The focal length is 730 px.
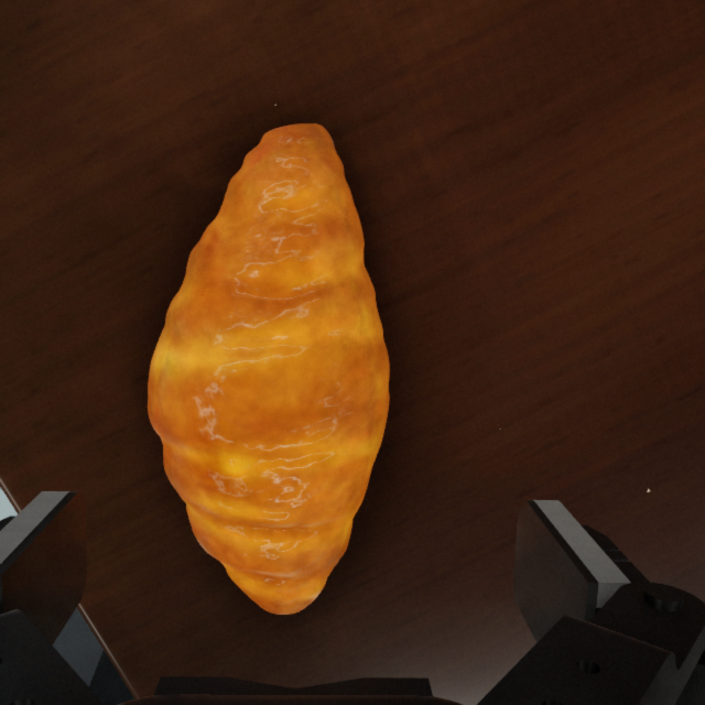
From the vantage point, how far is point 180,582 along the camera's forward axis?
248mm

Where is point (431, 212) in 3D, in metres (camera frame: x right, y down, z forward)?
(0.025, -0.045, 0.234)

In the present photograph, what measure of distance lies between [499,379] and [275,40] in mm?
129

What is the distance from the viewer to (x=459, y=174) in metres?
0.233

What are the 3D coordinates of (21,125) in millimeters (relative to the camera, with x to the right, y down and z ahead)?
(-98, -68, 216)

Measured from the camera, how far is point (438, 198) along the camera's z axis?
0.765 feet

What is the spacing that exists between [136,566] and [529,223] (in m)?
0.174

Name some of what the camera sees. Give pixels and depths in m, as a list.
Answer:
- orange croissant (302, 362): 0.193 m

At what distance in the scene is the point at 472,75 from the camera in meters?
0.227

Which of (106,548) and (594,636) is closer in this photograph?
(594,636)

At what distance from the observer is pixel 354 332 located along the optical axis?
202 mm

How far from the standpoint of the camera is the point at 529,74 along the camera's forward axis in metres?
0.229

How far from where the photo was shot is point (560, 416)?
0.826 feet

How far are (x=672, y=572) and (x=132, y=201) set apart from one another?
0.752 feet

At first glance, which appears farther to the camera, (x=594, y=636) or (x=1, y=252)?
(x=1, y=252)

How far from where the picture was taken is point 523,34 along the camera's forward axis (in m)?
0.227

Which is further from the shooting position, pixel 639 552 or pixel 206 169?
pixel 639 552

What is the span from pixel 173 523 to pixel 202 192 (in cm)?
10.9
